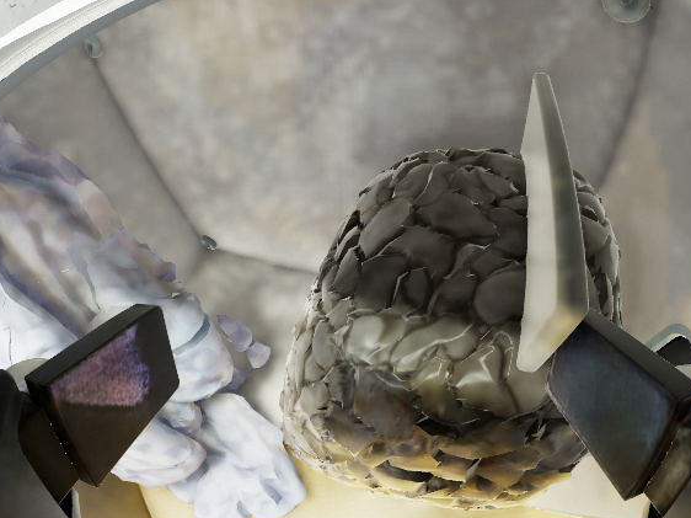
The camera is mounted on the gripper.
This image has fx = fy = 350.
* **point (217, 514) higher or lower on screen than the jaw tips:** lower
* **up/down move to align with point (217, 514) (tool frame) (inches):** 8 down
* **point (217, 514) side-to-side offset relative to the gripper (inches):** 5 to the left
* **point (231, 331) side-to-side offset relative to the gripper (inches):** 4 to the left
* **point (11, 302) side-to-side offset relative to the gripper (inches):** 7 to the left
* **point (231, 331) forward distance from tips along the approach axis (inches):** 6
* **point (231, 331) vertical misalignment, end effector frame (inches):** 3 down
